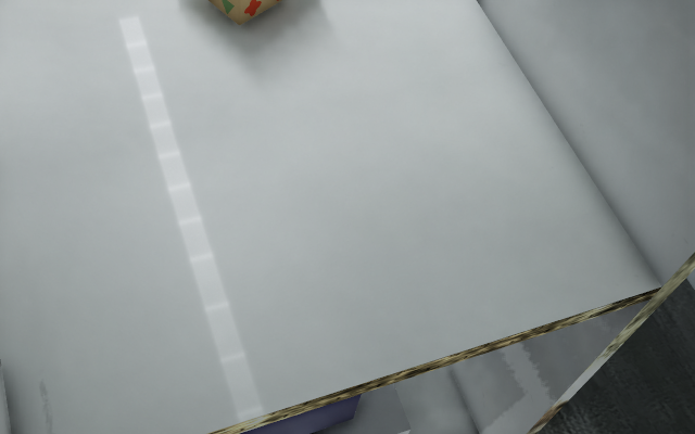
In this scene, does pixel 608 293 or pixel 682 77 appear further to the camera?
pixel 608 293

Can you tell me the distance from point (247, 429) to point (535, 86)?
0.236m

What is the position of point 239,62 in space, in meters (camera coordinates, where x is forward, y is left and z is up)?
(0.411, 0.057, 0.082)

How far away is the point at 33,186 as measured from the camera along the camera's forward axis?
35.6 cm

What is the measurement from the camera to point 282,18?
1.418 feet

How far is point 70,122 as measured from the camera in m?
0.378

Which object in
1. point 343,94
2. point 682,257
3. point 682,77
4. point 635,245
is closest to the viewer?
point 682,77

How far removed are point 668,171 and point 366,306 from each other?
0.472 ft

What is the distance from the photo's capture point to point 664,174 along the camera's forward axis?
0.340 m

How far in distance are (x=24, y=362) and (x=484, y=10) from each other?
0.309 meters

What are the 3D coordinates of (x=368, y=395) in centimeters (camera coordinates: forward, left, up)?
(55.6, -1.5, -12.8)

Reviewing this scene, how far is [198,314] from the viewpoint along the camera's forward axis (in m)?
0.330

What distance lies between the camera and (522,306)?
0.348 metres

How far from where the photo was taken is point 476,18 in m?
0.448

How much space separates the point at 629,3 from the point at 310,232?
17.2cm

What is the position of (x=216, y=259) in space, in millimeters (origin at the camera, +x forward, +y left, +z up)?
(345, 58, -19)

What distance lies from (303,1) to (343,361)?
219mm

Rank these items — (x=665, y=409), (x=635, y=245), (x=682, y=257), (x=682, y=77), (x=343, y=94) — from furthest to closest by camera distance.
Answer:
(x=665, y=409)
(x=343, y=94)
(x=635, y=245)
(x=682, y=257)
(x=682, y=77)

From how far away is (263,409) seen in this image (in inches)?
12.20

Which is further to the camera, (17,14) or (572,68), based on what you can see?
(17,14)

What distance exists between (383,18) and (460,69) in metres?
0.055

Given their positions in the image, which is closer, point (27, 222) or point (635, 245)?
point (27, 222)

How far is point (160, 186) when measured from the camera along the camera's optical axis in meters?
0.363
